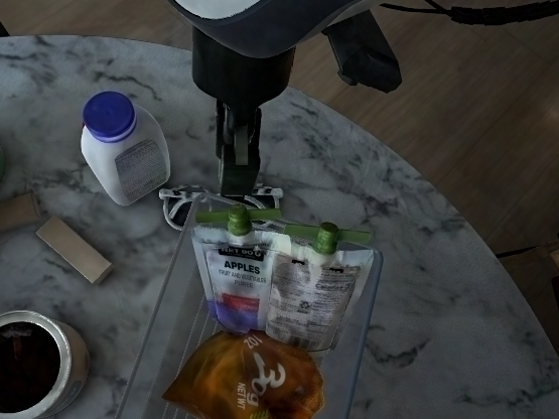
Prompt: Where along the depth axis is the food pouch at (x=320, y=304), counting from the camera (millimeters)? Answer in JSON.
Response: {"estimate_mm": 395}

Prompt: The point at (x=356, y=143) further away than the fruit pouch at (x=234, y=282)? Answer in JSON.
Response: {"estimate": true}

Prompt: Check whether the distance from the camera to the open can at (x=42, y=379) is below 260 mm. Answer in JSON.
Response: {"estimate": false}

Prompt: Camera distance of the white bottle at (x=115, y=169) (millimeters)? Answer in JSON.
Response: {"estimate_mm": 412}

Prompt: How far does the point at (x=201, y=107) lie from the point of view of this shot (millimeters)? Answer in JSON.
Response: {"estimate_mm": 540}

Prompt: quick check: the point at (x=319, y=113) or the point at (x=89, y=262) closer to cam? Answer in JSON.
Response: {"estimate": "point at (x=89, y=262)"}

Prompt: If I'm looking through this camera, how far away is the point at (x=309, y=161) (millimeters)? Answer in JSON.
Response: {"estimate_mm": 532}

